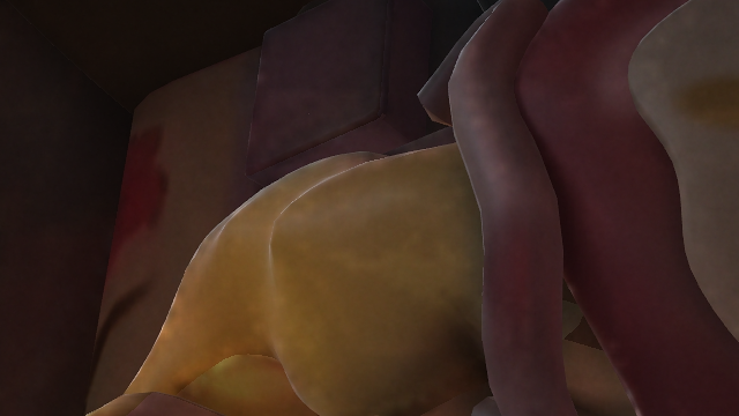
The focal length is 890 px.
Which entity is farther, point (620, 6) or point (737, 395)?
point (620, 6)

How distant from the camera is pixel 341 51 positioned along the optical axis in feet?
1.48

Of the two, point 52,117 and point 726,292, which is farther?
point 52,117

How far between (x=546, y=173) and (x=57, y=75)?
482 millimetres

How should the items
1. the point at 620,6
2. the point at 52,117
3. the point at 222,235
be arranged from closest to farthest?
the point at 620,6
the point at 222,235
the point at 52,117

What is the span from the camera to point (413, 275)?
0.848 feet

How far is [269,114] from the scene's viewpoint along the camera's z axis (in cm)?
46.7

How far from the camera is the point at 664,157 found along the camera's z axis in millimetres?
235

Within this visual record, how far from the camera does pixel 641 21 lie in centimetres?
25.4

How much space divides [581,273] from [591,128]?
0.129ft

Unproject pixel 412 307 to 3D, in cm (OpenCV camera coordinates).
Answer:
(1.3, 2.9, 25.8)

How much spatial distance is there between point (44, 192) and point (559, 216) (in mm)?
439

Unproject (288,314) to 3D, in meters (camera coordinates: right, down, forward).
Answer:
(-0.026, 0.035, 0.290)

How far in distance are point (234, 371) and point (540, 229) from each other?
0.15m

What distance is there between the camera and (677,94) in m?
0.23

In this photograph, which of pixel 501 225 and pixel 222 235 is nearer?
pixel 501 225

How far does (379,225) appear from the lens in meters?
0.27

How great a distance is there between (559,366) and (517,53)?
0.314 feet

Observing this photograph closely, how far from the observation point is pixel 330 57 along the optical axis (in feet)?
1.49

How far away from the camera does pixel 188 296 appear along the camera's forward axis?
35.6cm

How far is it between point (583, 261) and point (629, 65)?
0.185 ft

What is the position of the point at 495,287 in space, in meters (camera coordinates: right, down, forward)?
(0.033, 0.021, 0.232)

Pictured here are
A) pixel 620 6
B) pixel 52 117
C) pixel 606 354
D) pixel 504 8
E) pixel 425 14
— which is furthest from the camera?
pixel 52 117
